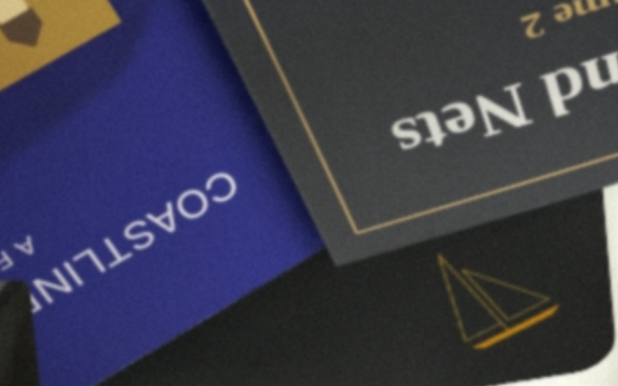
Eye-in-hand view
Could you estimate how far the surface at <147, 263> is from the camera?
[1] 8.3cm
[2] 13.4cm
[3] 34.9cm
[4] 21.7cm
[3]
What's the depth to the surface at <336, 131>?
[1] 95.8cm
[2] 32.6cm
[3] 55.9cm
[2]
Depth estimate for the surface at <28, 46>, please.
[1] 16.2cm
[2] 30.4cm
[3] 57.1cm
[2]
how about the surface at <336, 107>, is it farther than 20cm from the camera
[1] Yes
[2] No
[1]
